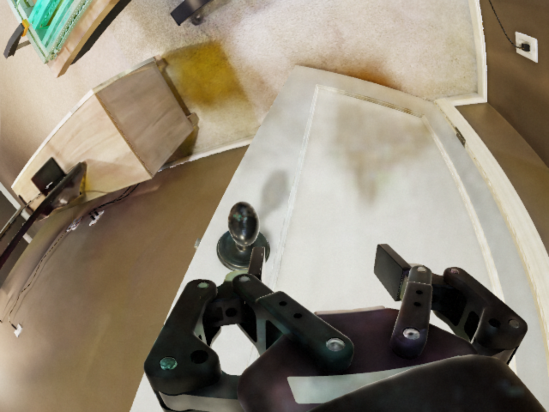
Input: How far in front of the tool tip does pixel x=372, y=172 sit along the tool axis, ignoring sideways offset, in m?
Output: That'd be 0.346 m.
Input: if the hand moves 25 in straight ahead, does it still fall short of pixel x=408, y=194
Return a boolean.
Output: False
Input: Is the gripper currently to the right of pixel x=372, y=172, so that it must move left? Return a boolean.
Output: False
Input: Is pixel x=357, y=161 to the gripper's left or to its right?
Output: Easy: right.
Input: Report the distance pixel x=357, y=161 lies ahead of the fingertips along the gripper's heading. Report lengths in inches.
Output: Pixel x=357, y=161 is 14.7 in ahead.
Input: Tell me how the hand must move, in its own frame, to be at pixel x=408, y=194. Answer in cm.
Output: Move the gripper 23.6 cm right, 2.4 cm down and 30.3 cm forward.
